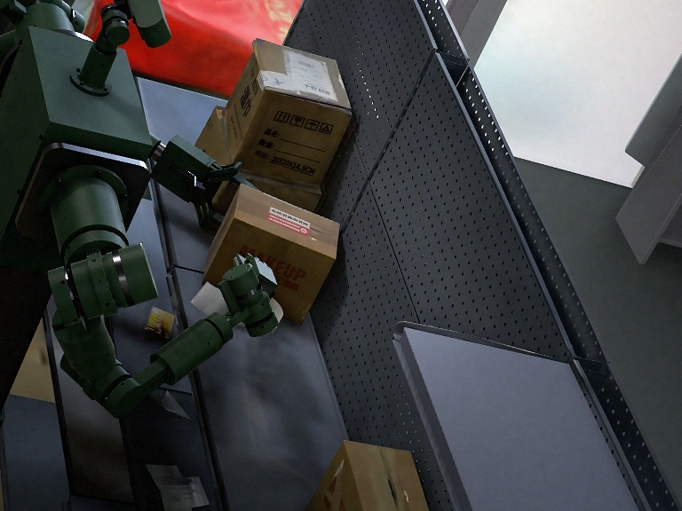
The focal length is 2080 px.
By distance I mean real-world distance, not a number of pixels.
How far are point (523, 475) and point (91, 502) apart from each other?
1664 mm

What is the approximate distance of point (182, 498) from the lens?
12.772ft

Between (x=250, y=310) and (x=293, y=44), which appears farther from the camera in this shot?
(x=293, y=44)

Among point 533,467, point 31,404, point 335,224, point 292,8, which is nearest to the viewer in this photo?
point 533,467

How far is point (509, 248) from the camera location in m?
3.380

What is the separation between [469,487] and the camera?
8.979 ft

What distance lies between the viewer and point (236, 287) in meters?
3.522

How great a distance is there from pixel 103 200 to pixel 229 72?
204.7 cm

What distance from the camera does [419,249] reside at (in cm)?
368.9

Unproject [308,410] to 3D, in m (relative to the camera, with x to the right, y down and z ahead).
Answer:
(-0.059, 0.281, 3.778)

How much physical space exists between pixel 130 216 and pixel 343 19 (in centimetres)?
106.9

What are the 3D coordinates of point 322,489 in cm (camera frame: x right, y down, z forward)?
(-3.0, 39.0, 347.1)

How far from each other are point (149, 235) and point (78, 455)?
1.736ft

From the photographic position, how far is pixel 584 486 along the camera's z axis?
2.854 meters

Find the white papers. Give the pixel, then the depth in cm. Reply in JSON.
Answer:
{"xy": [170, 479], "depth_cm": 392.5}

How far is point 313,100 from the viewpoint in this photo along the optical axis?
4010mm

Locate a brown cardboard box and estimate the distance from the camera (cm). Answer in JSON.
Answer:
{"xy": [310, 119], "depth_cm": 403.1}

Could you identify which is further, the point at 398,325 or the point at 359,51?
the point at 359,51

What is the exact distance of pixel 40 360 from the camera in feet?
17.620

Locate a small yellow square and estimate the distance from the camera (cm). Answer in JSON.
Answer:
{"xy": [162, 326], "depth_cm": 432.5}
